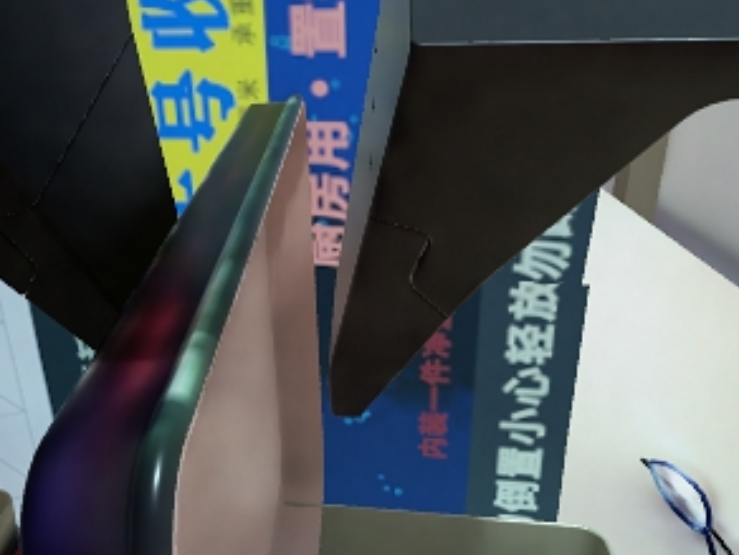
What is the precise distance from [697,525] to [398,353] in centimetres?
39.4

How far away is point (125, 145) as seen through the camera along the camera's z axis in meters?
0.094

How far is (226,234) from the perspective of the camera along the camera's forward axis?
92 millimetres

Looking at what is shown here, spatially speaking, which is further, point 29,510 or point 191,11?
point 191,11

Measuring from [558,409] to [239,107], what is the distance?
0.176 meters

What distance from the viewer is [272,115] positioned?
0.481 feet

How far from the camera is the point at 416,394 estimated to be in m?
0.342

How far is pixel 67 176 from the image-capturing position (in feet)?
0.257

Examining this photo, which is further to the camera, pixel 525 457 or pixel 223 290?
pixel 525 457

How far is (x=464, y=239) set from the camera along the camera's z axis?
0.242 ft

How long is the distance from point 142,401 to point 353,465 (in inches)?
12.24

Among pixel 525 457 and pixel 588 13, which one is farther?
pixel 525 457

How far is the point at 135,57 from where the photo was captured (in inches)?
3.91

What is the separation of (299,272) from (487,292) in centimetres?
15.1

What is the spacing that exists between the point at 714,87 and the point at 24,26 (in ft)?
0.185

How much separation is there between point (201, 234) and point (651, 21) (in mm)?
53

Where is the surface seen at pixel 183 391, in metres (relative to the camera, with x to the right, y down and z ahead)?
(-0.014, 0.008, 0.059)

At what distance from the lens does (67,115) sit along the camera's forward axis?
7.9 centimetres

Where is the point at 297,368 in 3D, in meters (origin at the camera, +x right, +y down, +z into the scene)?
(-0.017, 0.021, 0.188)

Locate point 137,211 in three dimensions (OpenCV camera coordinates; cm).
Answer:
(-2.8, -0.8, 9.7)

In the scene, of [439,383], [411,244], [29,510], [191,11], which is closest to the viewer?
[29,510]

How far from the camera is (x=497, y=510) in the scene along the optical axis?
376 millimetres

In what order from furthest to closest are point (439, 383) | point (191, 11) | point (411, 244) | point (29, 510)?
point (439, 383) > point (191, 11) > point (411, 244) > point (29, 510)
